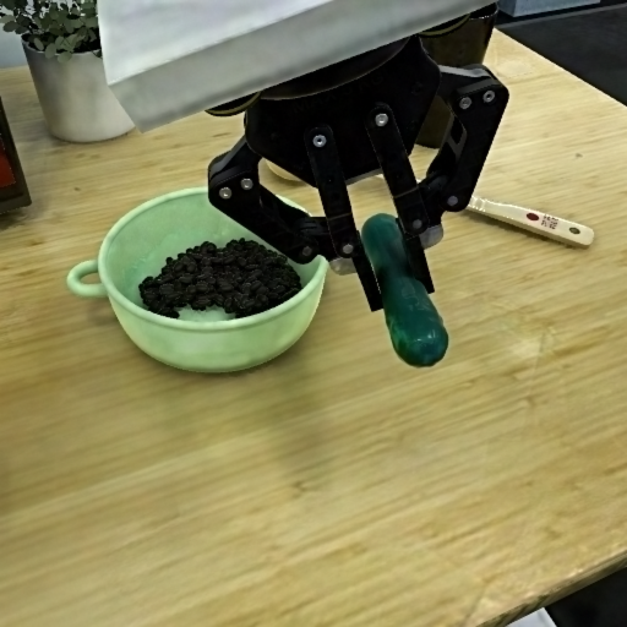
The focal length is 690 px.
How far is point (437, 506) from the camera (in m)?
0.383
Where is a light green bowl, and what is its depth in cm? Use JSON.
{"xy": [169, 225], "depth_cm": 52.1}
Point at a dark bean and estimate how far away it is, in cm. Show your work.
Location: (207, 292)
Edges: (187, 303), (214, 288)
Size in pixels = √((214 - 187)² + (303 - 288)²) = 31 px
Actual size ≈ 2.2 cm
Depth = focal length · actual size / size in pixels = 690 · 2.2 / 31 = 49.0 cm
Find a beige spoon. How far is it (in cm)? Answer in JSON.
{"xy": [478, 205], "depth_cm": 58.3}
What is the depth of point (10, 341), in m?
0.470
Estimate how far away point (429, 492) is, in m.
0.390
